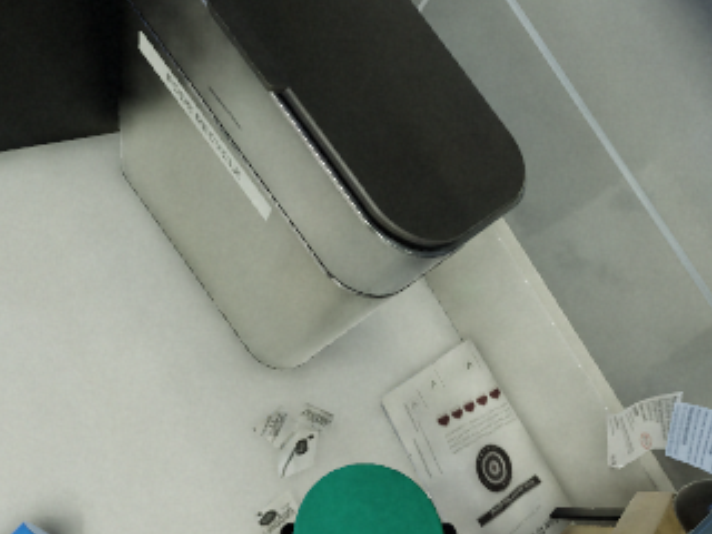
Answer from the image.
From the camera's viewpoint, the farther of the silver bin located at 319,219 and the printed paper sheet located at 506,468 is the printed paper sheet.
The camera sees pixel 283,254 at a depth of 25.0 centimeters.
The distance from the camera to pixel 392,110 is 22.1 centimeters.
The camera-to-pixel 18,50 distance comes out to 29.1 centimeters.
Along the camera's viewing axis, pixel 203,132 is 25.2 centimeters out.
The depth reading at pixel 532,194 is 38.1 centimeters.
